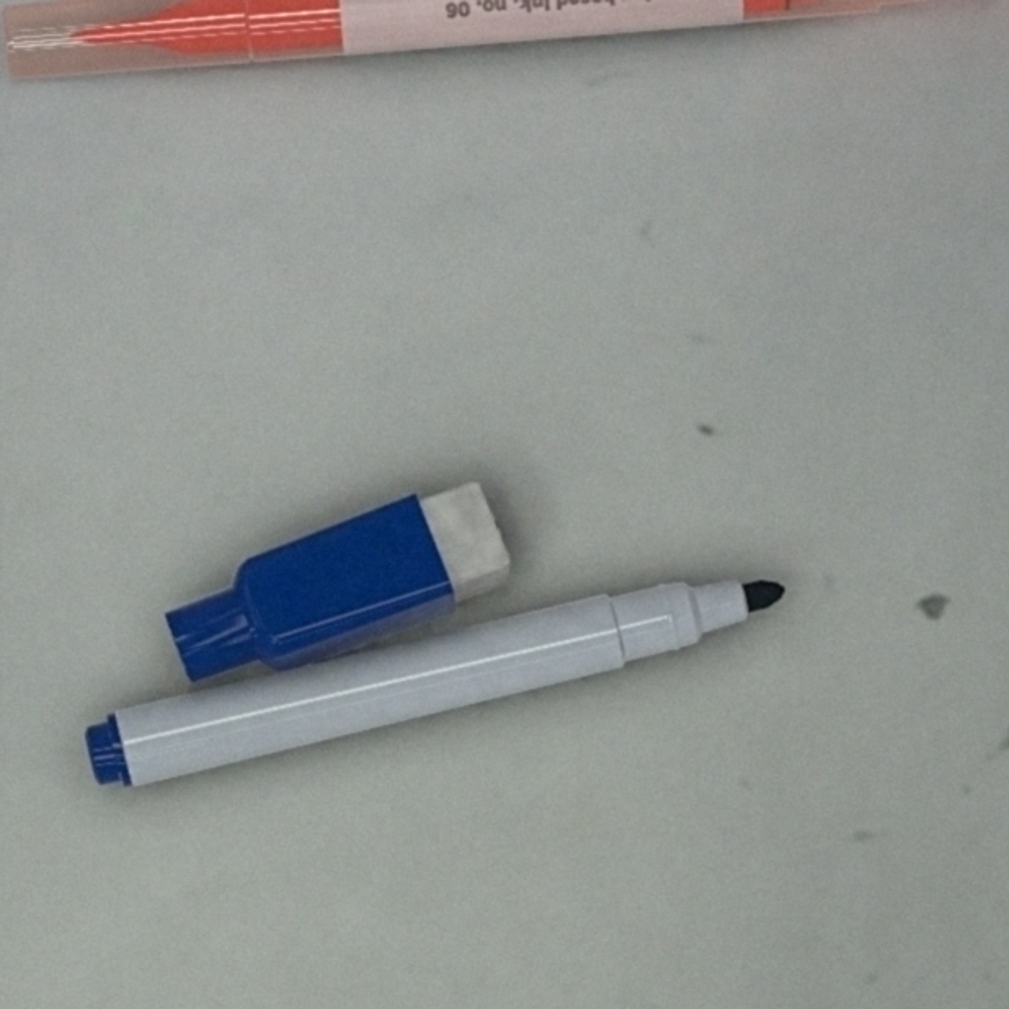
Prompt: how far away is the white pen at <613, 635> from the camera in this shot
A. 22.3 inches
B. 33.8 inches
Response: A. 22.3 inches

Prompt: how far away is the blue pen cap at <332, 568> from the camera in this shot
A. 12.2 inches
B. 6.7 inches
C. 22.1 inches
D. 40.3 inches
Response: C. 22.1 inches

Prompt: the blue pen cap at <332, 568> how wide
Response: 0.6 inches

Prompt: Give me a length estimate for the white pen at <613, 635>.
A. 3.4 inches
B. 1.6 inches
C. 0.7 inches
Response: A. 3.4 inches

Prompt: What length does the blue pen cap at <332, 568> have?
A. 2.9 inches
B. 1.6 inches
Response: B. 1.6 inches

